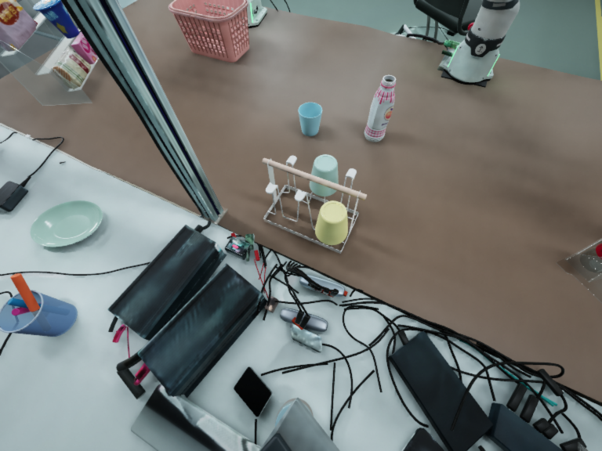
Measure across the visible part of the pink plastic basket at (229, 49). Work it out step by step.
Actual span ≈ 27.1 cm
Opposite edges: (181, 31), (248, 31)
Span in pixels = 248 - 181 = 67 px
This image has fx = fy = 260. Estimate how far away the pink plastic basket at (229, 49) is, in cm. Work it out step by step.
Depth = focal length * actual span / span in pixels = 260 * 27.1 / 67 = 105.2 cm
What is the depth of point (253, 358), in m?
0.568
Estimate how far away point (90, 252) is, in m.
0.702
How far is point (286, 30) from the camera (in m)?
1.254
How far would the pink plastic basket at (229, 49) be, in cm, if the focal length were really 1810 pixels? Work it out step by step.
Depth = focal length * actual span / span in pixels = 1810 * 27.1 / 67 = 732.1 cm
